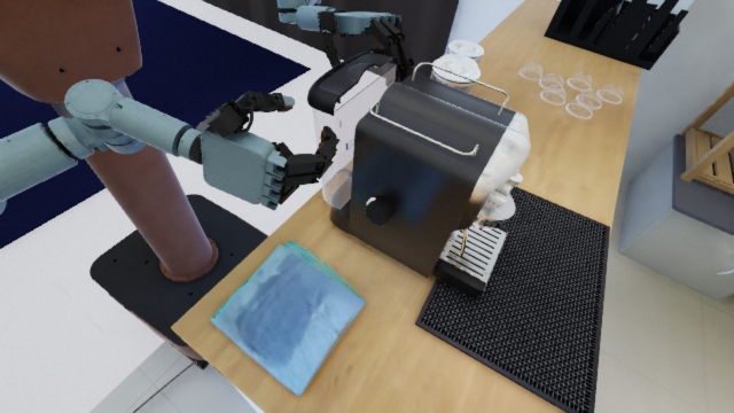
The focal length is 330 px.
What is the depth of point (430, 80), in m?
0.558
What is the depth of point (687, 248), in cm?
154.8
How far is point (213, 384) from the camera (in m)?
1.202
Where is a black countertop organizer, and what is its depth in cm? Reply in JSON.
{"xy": [614, 39], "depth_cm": 133.4}
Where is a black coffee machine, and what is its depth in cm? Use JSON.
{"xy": [418, 187], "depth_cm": 48.0}
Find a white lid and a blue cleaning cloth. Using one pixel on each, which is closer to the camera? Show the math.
White lid: at (469, 47), depth ~ 101.7 cm
Blue cleaning cloth: at (299, 294), depth ~ 58.7 cm
Depths: 58.7 < 101.7
Answer: blue cleaning cloth
